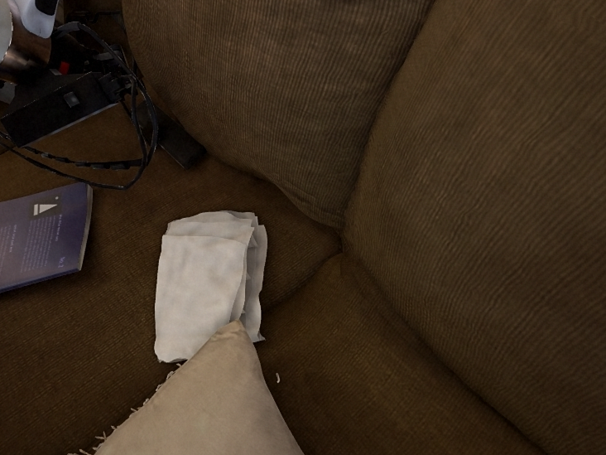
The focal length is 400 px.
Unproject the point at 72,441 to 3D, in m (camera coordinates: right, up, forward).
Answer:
(-0.277, -0.257, 0.472)

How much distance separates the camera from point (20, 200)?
606 millimetres

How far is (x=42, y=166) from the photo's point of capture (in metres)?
0.538

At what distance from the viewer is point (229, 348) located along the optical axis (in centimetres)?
40.9

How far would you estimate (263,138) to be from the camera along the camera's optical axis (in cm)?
48.3

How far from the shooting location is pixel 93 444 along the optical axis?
0.476m

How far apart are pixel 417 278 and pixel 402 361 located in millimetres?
124

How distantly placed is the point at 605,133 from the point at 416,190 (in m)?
0.133

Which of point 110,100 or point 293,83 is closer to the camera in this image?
point 293,83

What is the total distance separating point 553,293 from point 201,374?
0.311 meters

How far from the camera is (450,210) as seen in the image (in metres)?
0.309

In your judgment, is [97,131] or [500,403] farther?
[97,131]

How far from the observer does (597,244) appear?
0.776 ft

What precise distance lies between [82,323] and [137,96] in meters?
0.446

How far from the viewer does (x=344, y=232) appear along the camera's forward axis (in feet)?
1.751

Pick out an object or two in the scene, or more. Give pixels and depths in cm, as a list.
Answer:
- black bent wire (71, 18): 82.8 cm
- white folded cloth (199, 265): 51.6 cm
- dark remote (177, 137): 66.3 cm
- purple book (48, 224): 58.2 cm

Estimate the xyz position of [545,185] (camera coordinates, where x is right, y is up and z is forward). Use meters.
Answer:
(0.149, 0.026, 0.249)

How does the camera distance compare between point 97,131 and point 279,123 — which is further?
point 97,131
